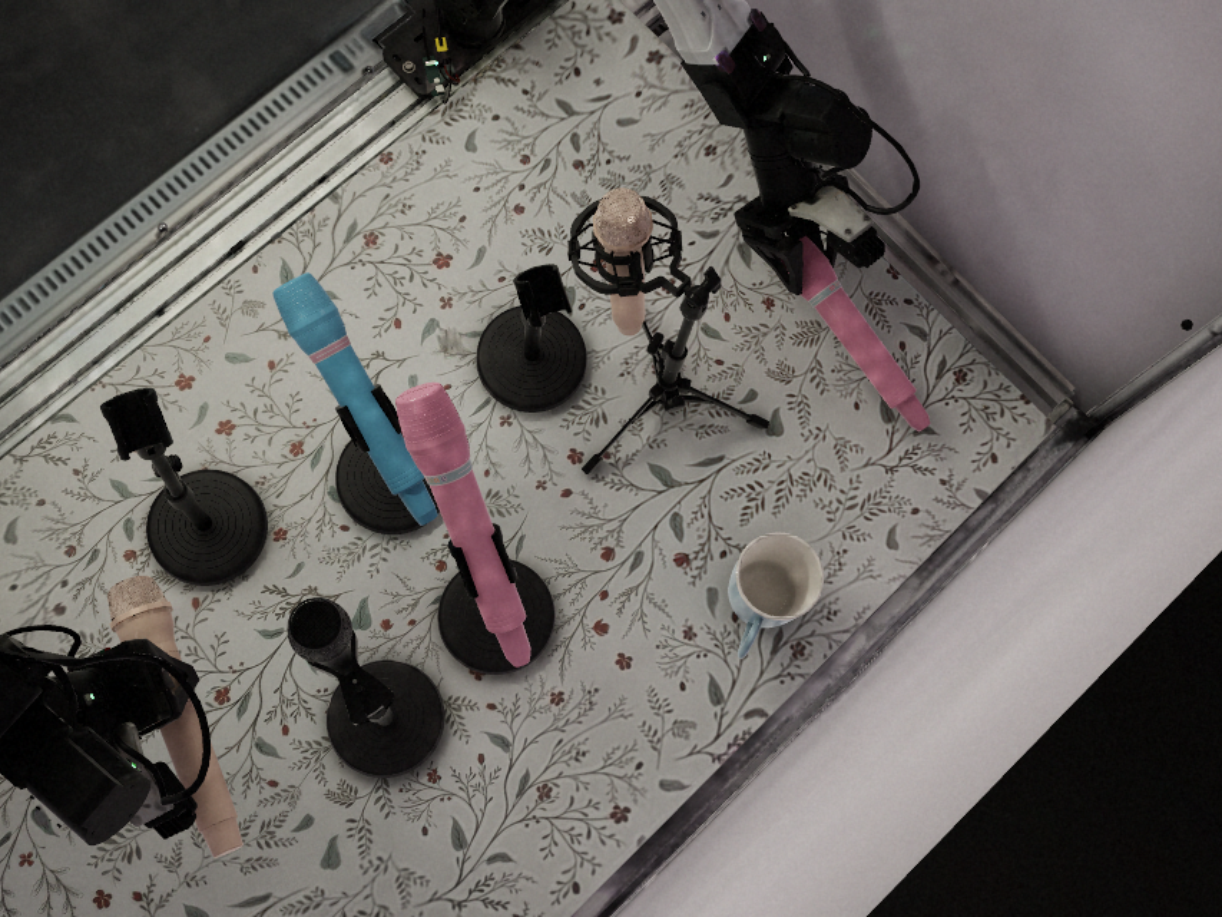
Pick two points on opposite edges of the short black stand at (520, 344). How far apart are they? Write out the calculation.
Actual size ≈ 10.8 cm
Edges: (475, 361), (575, 326)
Apparent size = √((575 − 475)² + (361 − 326)²) = 106 px
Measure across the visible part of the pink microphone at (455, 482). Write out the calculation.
Actual size ≈ 23.1 cm
Edges: (413, 387), (530, 649)
Apparent size = √((530 − 413)² + (649 − 387)²) = 287 px
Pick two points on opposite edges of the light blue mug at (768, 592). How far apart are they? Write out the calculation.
Actual size ≈ 7.7 cm
Edges: (740, 554), (789, 621)
Apparent size = √((789 − 740)² + (621 − 554)²) = 83 px
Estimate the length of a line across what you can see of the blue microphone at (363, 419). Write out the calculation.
Actual size ≈ 23.0 cm
Edges: (291, 279), (415, 519)
Apparent size = √((415 − 291)² + (519 − 279)²) = 270 px
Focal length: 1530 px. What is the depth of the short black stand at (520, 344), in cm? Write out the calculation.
Depth = focal length × actual size / apparent size = 1530 × 10.8 / 106 = 155.9 cm
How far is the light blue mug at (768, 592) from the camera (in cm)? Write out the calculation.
Depth = focal length × actual size / apparent size = 1530 × 7.7 / 83 = 141.9 cm
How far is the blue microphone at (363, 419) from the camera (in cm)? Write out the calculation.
Depth = focal length × actual size / apparent size = 1530 × 23.0 / 270 = 130.3 cm
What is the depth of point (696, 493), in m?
1.554
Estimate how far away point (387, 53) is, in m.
1.625
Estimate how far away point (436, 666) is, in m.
1.487
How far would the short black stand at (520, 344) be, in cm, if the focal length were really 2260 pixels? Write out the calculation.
Depth = focal length × actual size / apparent size = 2260 × 10.8 / 106 = 230.3 cm
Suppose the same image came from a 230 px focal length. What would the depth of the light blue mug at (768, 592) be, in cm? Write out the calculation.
Depth = focal length × actual size / apparent size = 230 × 7.7 / 83 = 21.3 cm
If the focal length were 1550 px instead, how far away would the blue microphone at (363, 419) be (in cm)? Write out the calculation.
Depth = focal length × actual size / apparent size = 1550 × 23.0 / 270 = 132.0 cm
